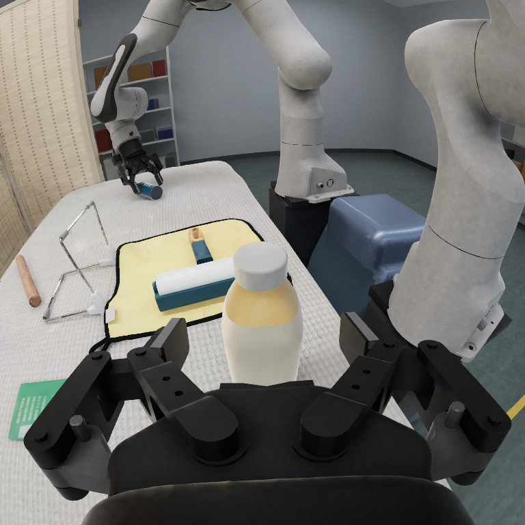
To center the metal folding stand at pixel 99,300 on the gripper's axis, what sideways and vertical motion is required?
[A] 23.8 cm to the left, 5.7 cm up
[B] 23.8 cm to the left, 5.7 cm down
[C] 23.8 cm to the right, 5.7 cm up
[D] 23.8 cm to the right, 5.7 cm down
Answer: B
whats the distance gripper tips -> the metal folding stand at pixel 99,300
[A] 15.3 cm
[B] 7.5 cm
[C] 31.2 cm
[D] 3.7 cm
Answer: C
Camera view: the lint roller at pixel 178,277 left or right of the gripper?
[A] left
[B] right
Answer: A
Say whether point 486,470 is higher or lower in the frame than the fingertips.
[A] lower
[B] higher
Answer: A
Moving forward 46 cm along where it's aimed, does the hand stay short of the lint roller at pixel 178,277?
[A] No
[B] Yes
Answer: A
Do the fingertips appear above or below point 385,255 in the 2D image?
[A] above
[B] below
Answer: B
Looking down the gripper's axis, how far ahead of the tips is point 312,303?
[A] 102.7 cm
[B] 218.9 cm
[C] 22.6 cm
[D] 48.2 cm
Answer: C
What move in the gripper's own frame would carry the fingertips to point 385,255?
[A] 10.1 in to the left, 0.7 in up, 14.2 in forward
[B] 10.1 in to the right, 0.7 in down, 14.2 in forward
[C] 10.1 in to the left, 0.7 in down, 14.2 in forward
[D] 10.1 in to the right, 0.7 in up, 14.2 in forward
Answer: B
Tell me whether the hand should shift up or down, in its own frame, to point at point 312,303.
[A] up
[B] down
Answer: B
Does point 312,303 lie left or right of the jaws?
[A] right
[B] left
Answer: A
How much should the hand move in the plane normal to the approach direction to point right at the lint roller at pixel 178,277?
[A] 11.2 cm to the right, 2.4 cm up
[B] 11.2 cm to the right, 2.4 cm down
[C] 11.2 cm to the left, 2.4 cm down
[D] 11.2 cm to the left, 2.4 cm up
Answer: C
